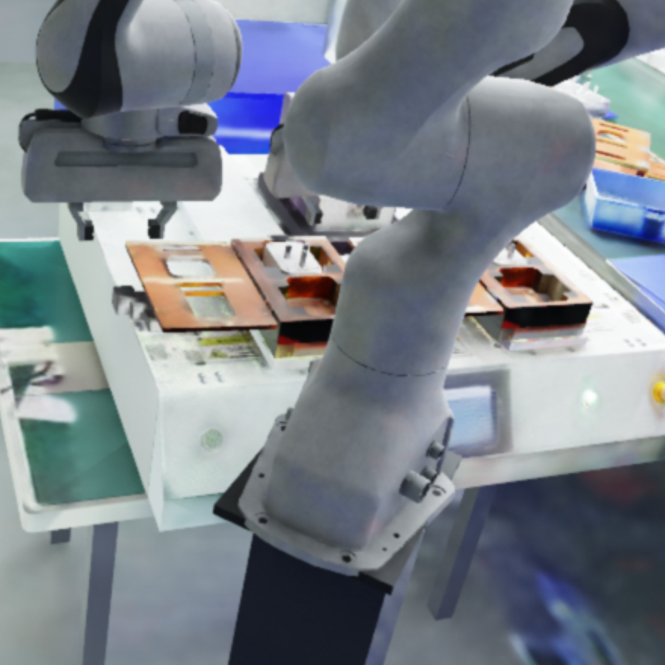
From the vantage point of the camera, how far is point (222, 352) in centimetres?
114.8

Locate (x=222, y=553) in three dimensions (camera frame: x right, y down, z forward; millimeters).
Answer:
(-204, 411, 1881)

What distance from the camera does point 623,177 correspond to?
164.2cm

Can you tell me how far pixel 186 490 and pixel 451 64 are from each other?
0.574 m

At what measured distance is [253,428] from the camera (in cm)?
110.9

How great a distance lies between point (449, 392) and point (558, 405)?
16.2 cm

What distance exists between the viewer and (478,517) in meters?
1.719

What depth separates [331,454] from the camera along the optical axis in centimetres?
85.8

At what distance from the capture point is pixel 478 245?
0.807 meters

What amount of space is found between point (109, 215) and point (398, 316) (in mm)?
672

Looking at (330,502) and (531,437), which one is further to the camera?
(531,437)

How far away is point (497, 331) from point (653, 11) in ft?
1.629

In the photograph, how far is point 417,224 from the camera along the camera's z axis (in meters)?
0.857

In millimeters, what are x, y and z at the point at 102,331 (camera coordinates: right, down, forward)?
(-304, -1, 1319)

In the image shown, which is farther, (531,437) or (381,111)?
(531,437)

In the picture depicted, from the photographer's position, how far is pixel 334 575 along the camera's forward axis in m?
0.965

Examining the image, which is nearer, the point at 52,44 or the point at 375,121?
the point at 375,121
